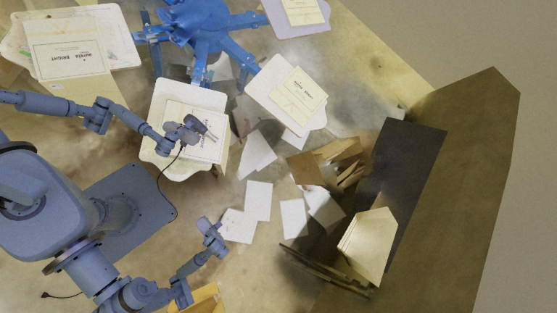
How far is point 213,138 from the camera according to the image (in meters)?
1.373

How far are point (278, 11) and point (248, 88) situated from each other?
0.658 m

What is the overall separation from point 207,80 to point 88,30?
73.0 cm

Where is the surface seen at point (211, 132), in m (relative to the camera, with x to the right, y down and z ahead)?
(-0.365, -0.128, 1.382)

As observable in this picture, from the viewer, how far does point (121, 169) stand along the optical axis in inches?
68.78

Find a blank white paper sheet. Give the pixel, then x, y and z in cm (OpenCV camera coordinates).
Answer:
(260,192), at (-17.5, 34.0, 240.1)

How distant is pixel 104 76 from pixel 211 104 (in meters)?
0.547

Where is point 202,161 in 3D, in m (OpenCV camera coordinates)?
(-0.412, 0.030, 1.378)

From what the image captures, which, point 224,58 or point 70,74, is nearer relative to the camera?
point 70,74

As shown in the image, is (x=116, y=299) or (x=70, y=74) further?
(x=70, y=74)

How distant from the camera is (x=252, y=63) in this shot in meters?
1.641

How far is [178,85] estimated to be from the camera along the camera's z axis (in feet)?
4.670

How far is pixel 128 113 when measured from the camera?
3.336 feet

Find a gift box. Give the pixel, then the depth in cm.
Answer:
(288, 93), 164.5 cm

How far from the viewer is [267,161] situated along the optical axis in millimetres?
2496

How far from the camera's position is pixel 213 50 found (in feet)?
5.345

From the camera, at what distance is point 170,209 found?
1.796 meters

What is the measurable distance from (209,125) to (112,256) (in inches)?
42.23
